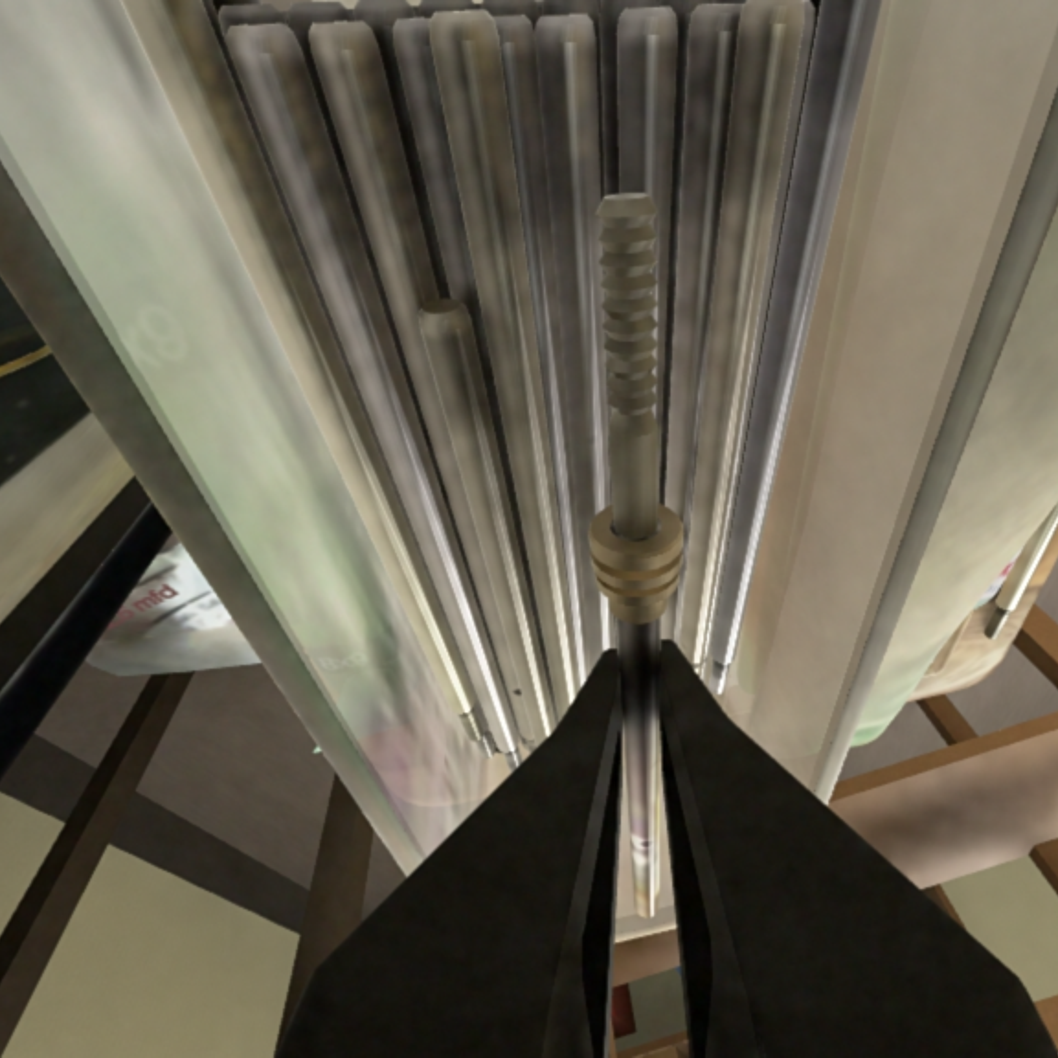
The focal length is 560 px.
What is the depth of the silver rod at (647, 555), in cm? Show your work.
Actual size ≈ 1.5 cm
Endpoints: (589, 555), (683, 555)
Apparent size = 683 - 589 = 94 px
Depth = focal length * actual size / apparent size = 560 * 1.5 / 94 = 8.9 cm
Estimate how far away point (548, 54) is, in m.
0.07
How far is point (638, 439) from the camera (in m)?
0.07
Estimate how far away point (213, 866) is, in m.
1.37
